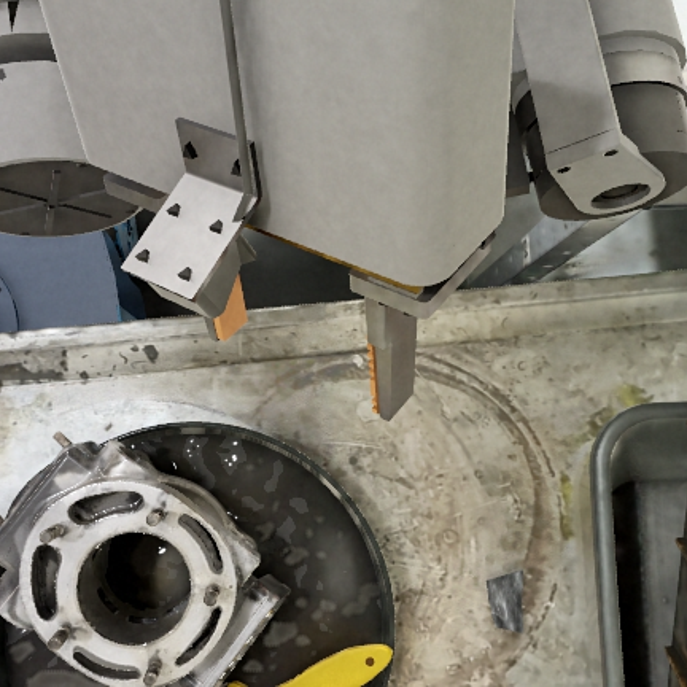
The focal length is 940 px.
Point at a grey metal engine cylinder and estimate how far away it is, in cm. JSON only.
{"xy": [159, 649], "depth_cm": 56.3}
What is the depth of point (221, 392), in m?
0.70
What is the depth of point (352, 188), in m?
0.24
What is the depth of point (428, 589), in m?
0.69
